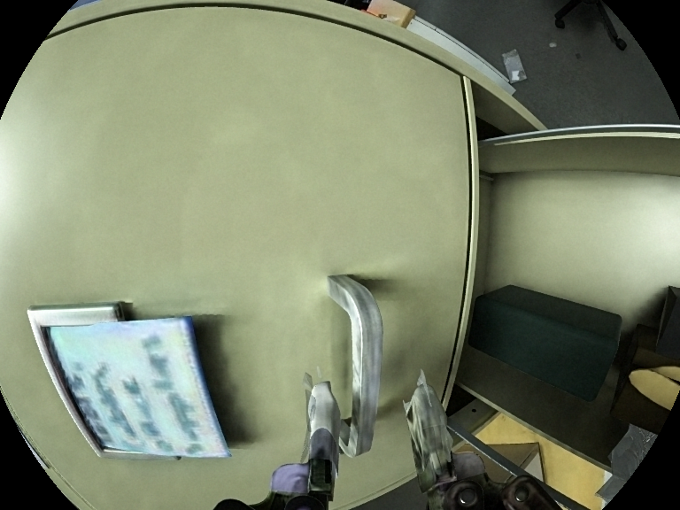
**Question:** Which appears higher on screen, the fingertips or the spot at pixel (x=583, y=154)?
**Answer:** the spot at pixel (x=583, y=154)

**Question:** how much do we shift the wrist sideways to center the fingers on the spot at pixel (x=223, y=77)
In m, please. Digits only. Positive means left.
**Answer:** +0.059

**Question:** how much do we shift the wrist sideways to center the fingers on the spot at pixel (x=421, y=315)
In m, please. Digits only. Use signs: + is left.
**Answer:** -0.032

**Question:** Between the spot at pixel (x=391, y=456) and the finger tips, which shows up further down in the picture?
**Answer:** the spot at pixel (x=391, y=456)

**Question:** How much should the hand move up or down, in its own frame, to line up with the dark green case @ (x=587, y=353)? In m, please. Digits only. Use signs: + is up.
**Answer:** -0.086

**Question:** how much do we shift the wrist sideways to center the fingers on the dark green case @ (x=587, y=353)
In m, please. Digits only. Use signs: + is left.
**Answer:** -0.268

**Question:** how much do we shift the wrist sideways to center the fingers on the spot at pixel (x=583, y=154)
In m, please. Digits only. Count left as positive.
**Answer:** -0.270

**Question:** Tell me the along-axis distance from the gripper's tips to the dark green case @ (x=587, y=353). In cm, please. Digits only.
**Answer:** 4.0

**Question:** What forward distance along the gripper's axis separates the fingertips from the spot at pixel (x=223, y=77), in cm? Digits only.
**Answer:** 3.6

